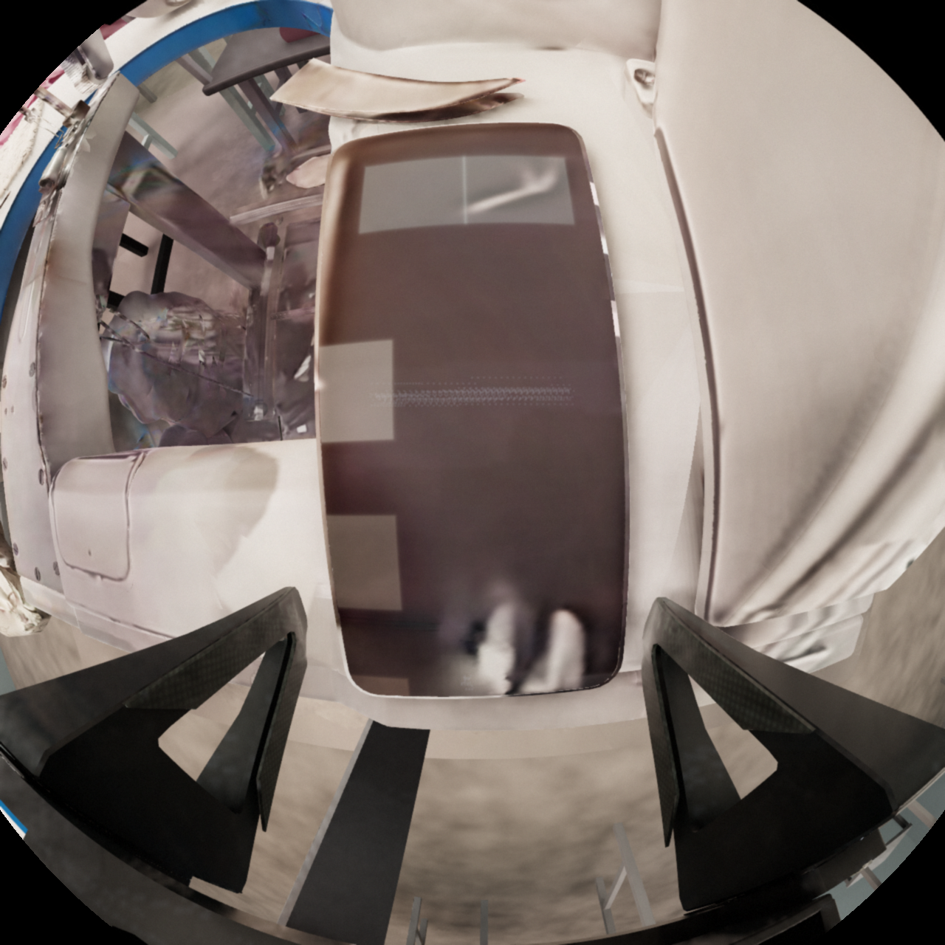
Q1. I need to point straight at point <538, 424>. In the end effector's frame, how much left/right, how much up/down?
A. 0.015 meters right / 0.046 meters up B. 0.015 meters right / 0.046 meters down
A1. A

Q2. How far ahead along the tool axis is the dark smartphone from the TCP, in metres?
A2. 0.020 meters.

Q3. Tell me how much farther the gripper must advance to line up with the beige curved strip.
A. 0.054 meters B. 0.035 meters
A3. A

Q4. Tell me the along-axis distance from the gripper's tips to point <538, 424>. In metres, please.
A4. 0.016 meters.

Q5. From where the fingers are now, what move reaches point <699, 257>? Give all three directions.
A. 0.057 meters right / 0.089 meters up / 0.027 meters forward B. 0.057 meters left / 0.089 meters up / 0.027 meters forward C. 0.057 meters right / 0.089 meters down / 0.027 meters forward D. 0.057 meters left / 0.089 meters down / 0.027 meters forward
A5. A

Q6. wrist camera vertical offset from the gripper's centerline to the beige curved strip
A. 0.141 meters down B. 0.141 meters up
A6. B

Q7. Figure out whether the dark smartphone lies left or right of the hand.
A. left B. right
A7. A

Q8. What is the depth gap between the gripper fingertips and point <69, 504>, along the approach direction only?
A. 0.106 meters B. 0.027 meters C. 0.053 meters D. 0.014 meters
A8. B

